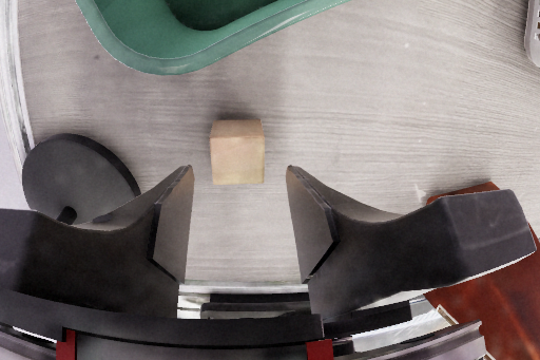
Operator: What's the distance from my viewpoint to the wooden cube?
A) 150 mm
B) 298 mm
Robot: A
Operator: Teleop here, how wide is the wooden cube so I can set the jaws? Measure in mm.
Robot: 30 mm
